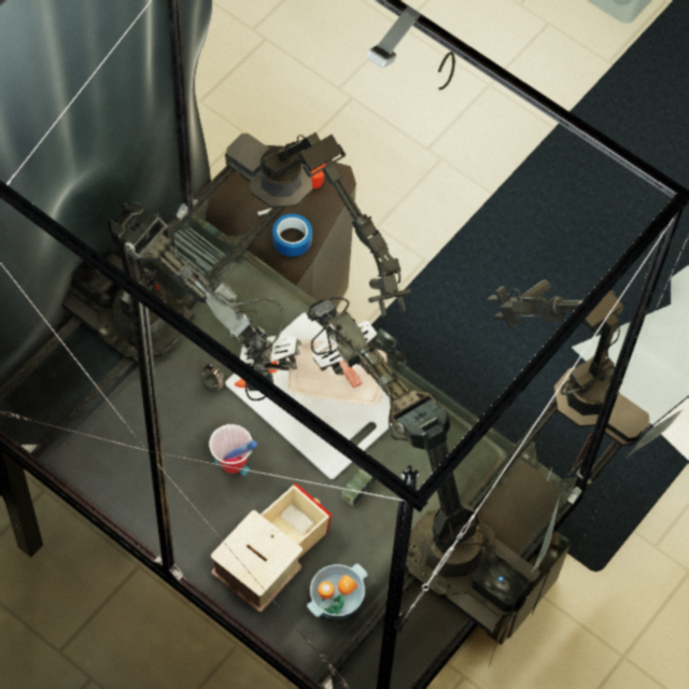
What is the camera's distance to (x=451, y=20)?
6097mm

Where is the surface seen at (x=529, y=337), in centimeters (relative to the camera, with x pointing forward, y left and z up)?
(556.1, -53.0, 2.0)

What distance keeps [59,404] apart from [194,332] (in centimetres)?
142.9

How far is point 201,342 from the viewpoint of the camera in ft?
10.48

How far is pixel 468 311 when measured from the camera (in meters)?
5.59

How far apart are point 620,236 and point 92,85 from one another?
214.9 centimetres

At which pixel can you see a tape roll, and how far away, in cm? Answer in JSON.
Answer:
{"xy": [306, 229], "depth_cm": 500.4}

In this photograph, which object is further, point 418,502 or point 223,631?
point 223,631

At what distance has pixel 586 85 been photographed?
6.00 metres

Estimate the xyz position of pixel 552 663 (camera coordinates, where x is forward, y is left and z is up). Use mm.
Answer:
(5104, -549, -840)

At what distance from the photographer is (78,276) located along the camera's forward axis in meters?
4.63

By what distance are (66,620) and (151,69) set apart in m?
1.62

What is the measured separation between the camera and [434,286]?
18.467 feet

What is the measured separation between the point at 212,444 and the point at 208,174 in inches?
31.28

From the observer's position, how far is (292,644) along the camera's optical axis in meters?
4.31

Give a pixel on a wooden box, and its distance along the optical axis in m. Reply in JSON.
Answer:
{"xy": [252, 553], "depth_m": 4.287}

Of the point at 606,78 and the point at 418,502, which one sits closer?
the point at 418,502

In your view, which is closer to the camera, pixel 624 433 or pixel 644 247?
pixel 644 247

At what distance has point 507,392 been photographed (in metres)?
3.17
